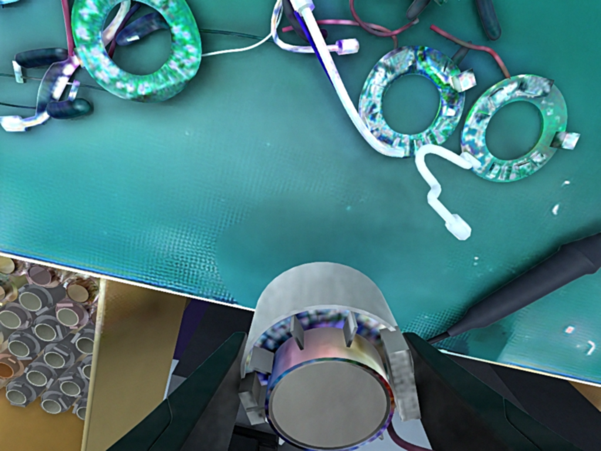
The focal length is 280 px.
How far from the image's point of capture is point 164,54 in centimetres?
15.3

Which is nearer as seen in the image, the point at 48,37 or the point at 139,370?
the point at 48,37

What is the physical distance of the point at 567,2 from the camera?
0.474 ft

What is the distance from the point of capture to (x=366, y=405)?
0.305 ft

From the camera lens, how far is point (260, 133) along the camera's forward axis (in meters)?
0.17

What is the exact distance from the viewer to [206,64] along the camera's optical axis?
6.09 inches

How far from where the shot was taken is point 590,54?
0.15 m

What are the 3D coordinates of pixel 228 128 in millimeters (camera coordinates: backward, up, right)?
(-165, 57, -42)

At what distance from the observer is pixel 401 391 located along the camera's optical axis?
0.08 m

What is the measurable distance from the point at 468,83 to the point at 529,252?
12.0 cm

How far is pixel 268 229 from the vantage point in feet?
0.61

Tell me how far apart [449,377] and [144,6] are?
0.21 m

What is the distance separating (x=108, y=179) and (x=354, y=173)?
152 mm

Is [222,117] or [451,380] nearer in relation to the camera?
[451,380]

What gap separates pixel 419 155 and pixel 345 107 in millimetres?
43

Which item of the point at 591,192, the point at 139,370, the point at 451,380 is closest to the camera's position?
the point at 451,380

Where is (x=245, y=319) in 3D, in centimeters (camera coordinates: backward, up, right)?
(-31.4, -10.4, -6.2)
